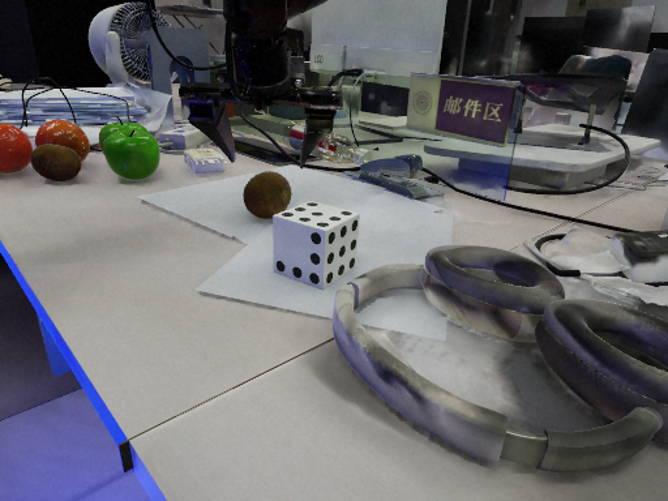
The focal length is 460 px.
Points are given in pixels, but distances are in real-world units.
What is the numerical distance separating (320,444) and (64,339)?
20.8cm

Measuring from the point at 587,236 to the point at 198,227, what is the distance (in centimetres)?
45.6

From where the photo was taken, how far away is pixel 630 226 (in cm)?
61.2

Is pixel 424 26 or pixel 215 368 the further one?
pixel 424 26

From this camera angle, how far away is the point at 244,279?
422 mm

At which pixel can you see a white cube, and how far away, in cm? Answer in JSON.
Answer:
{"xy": [318, 249], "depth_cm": 39.7}

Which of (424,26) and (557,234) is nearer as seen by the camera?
(557,234)

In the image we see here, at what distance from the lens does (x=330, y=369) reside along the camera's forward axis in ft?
1.029

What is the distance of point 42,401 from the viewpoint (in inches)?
51.60

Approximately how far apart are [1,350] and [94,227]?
1.320 meters

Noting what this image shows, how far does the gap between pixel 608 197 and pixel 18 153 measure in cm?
92.6

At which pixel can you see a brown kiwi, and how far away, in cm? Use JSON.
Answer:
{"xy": [273, 188], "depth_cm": 54.3}

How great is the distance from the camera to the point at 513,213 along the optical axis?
64.5 cm

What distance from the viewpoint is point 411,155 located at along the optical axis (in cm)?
67.5

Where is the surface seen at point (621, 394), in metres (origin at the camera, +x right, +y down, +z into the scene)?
(0.161, 0.081, 0.259)

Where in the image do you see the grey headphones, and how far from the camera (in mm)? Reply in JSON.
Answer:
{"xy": [599, 368], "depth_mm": 268}

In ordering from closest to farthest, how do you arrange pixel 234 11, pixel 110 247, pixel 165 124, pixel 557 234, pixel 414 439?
pixel 414 439, pixel 234 11, pixel 110 247, pixel 557 234, pixel 165 124

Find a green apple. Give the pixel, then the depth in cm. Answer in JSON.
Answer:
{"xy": [124, 161], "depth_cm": 68.7}

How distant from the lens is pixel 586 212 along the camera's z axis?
663mm

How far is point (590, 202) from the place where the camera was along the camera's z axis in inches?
27.81

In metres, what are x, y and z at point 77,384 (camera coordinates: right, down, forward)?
(-0.766, 0.399, 1.381)
